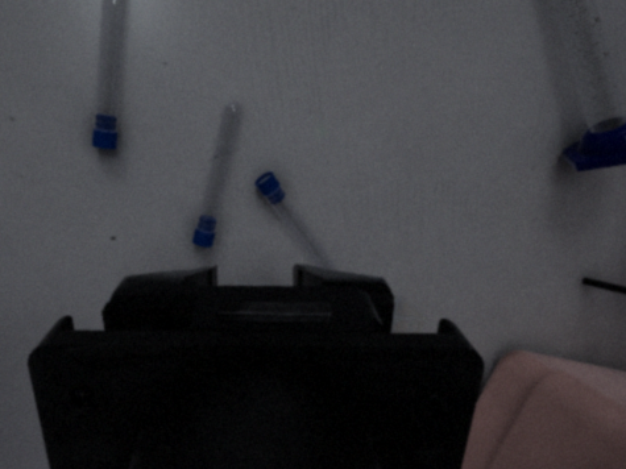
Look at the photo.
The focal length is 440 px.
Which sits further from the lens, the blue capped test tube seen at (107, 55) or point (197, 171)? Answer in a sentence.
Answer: Point (197, 171) is further.
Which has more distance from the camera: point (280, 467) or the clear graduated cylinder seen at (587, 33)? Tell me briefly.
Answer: The clear graduated cylinder seen at (587, 33), I'd say.
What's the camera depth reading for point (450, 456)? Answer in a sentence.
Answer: It's 112 mm away.
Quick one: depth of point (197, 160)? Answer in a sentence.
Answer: The depth is 249 mm.
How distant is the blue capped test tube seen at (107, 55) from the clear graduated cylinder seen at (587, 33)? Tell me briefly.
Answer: Approximately 274 mm.
